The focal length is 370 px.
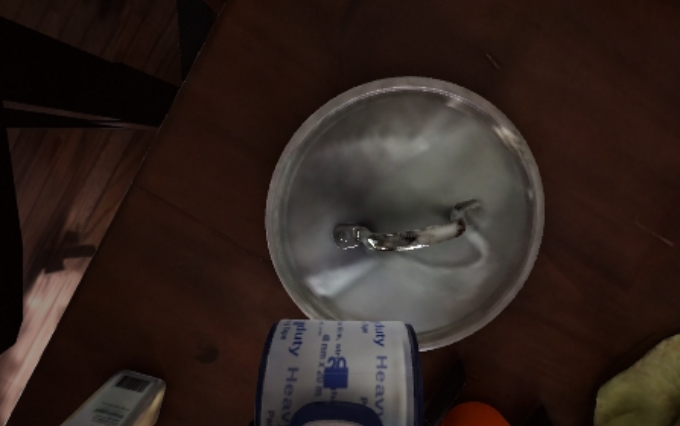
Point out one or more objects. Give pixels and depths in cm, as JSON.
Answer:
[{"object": "steel pot lid", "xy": [429, 253], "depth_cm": 25.2}, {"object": "spice jar", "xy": [123, 397], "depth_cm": 28.2}]

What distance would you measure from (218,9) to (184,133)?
11.9 centimetres

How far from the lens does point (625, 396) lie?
0.297m

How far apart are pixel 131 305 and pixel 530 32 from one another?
375 mm

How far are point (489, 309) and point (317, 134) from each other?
6.88 inches

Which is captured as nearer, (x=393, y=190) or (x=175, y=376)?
(x=393, y=190)

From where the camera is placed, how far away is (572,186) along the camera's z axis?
0.933ft

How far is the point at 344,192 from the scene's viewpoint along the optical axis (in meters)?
0.246

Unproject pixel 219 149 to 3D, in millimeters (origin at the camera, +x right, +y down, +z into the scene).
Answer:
(-92, -48, 284)

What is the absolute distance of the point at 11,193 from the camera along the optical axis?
0.362 meters

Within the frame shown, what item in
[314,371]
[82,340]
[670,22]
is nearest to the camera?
[314,371]

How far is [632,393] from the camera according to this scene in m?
0.293

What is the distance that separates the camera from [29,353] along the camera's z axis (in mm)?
1138

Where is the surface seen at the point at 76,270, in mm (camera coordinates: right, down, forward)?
(-770, 167, 1095)

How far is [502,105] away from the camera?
0.275 metres

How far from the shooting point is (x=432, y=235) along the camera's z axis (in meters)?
0.204

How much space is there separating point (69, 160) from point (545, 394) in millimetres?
1225

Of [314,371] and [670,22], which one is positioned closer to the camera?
[314,371]
